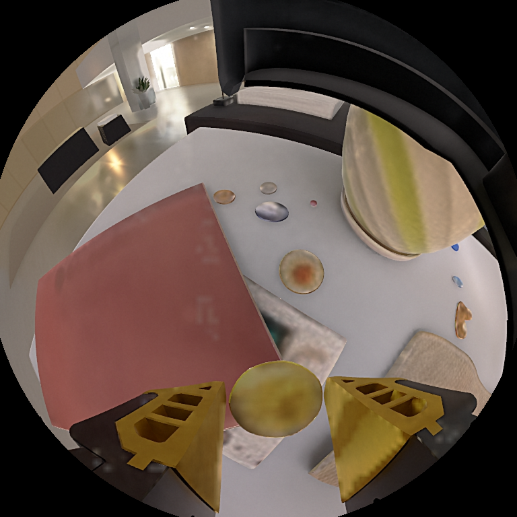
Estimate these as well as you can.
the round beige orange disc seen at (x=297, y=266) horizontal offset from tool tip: Right 2.9 centimeters.
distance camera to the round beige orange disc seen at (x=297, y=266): 17.9 centimeters.
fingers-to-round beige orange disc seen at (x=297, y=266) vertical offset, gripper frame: Up 4.7 centimeters.
